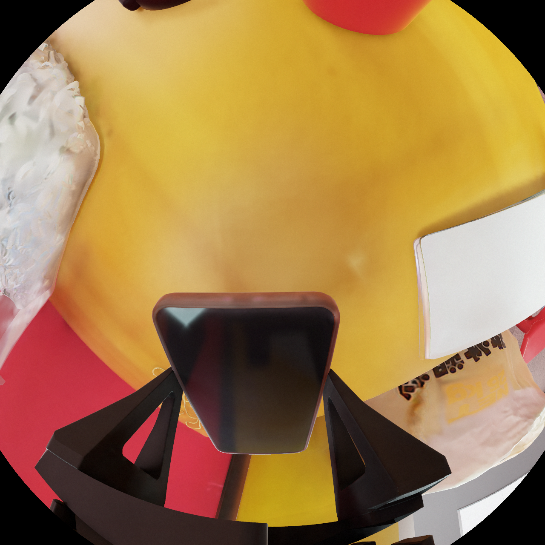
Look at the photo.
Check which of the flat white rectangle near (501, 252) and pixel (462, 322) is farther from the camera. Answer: pixel (462, 322)
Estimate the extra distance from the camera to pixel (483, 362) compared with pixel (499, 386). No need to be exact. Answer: 4 centimeters
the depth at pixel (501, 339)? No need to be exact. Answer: 22 centimeters
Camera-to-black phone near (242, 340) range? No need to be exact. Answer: 9 centimeters
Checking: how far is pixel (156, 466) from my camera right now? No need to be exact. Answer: 7 centimeters
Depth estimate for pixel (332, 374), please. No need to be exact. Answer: 10 centimeters
